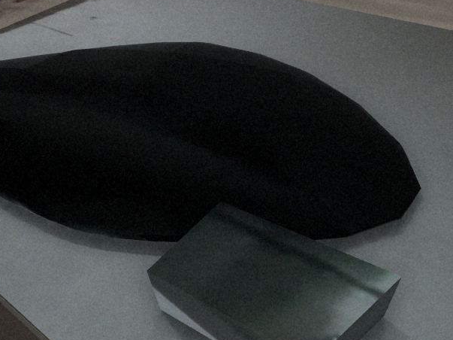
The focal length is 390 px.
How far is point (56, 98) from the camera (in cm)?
21.6
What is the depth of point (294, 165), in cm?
17.4
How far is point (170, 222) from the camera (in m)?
0.161
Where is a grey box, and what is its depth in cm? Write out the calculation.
Pixel: (284, 308)
Edges: (184, 235), (360, 339)
Apparent size = √((360 − 184)² + (339 − 235)²) = 204 px
True size ≈ 6.7 cm
Distance from the camera = focal length × true size ÷ apparent size = 390 × 6.7 ÷ 204 = 12.8 cm
